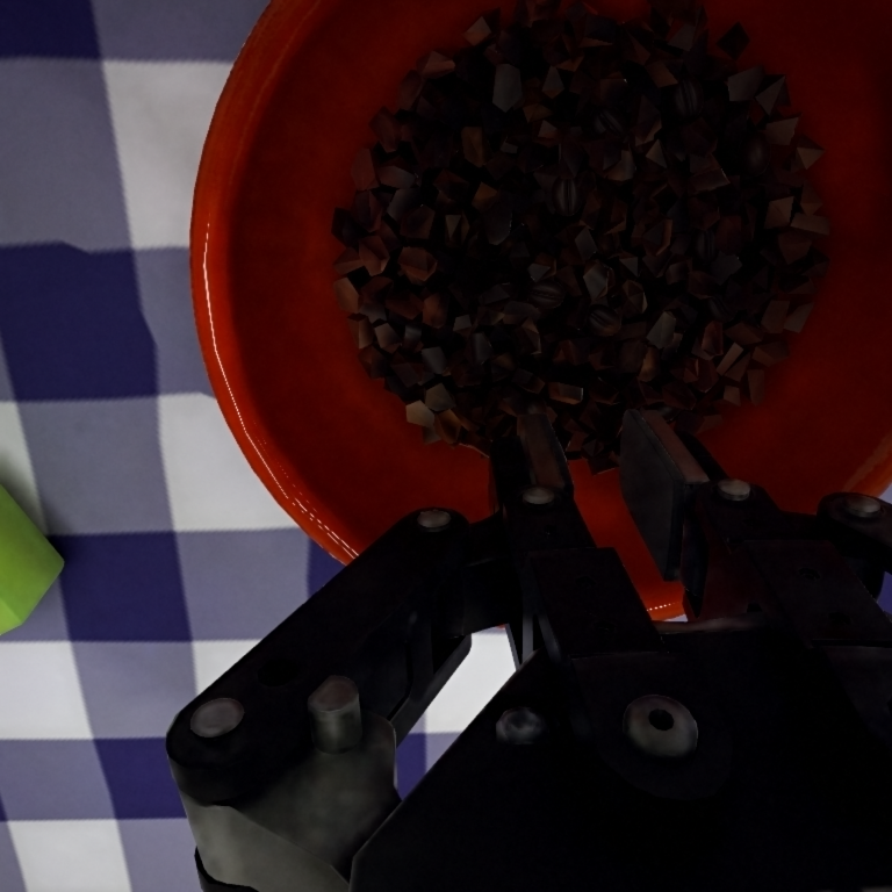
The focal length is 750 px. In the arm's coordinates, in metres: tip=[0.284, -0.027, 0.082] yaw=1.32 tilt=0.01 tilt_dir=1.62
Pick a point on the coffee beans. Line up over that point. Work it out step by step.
Coffee beans: pixel (423, 206)
Going straight down, the gripper lands at: (559, 402)
Offset right in the image ≈ -0.035 m
Offset up in the image ≈ 0.052 m
Image right, in the arm's axes = (cos(yaw), sin(yaw)) = (cos(1.32), sin(1.32)) = (0.248, 0.969)
Image up, in the arm's axes = (-sin(yaw), cos(yaw)) = (-0.969, 0.248)
Move = offset right · image right + offset up · image up = -0.035 · (0.248, 0.969) + 0.052 · (-0.969, 0.248) = (-0.059, -0.021) m
Goal = tip + move = (0.284, -0.027) + (-0.059, -0.021) = (0.225, -0.048) m
Distance to move = √((-0.059)² + (-0.021)²) = 0.063 m
Lined up before the move (within 0.02 m)? 0.063 ≥ 0.02, so no
